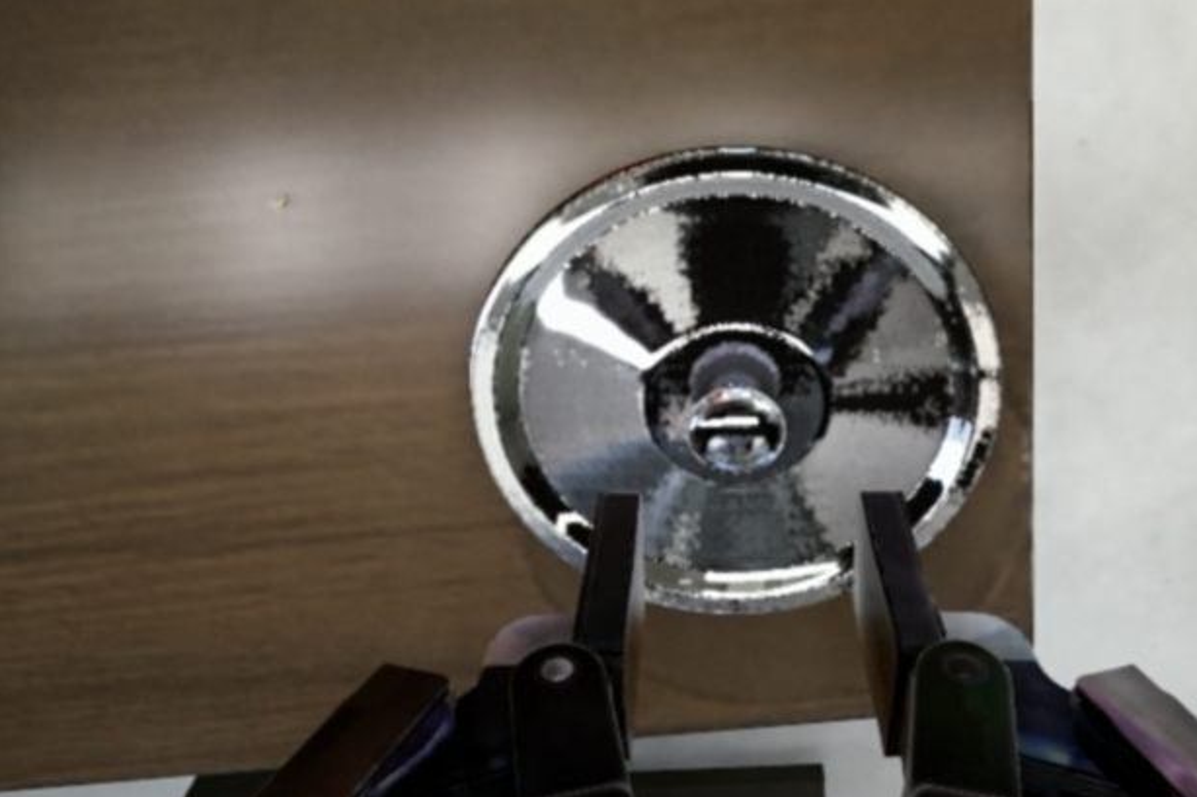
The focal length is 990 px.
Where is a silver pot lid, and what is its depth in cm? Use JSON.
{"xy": [730, 384], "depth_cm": 18.0}
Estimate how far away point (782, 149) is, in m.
0.165
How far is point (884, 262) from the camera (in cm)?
17.4
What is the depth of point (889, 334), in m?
0.179
